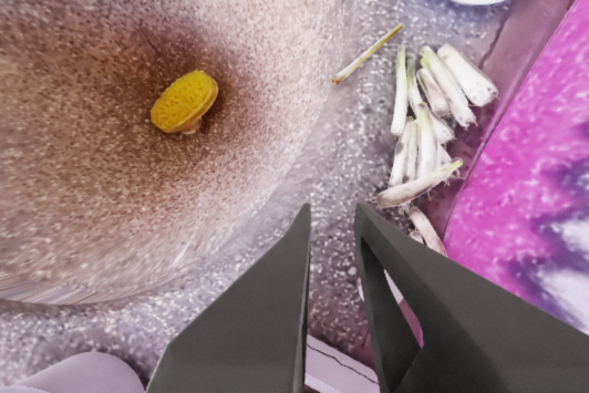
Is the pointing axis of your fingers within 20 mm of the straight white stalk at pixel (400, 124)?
No
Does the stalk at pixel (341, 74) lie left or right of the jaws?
right
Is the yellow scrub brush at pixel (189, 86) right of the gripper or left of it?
It's left for the yellow scrub brush at pixel (189, 86).
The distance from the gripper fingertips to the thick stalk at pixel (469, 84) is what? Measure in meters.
I estimate 0.164 m.
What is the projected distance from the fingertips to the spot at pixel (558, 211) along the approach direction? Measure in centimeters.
Around 3.2 cm forward.
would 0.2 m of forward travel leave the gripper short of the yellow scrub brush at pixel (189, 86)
Yes
